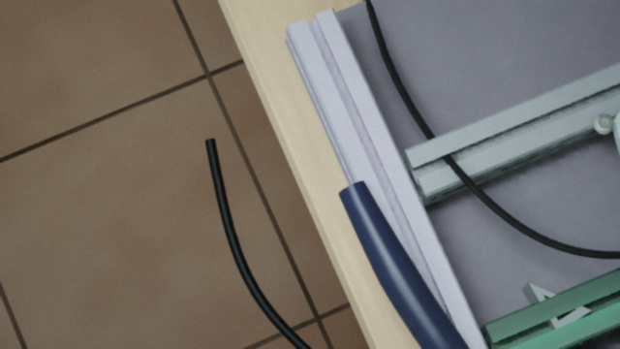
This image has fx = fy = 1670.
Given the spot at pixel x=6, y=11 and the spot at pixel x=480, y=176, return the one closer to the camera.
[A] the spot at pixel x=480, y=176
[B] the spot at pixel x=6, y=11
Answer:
[A]
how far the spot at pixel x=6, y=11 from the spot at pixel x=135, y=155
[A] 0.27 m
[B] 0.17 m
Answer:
[A]
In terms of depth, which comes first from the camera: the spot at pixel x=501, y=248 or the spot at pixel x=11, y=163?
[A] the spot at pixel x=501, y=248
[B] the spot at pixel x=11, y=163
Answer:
[A]
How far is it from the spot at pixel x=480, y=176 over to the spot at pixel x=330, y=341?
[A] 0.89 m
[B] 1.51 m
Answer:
[A]
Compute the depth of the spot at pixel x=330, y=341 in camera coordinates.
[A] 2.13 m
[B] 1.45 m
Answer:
[A]
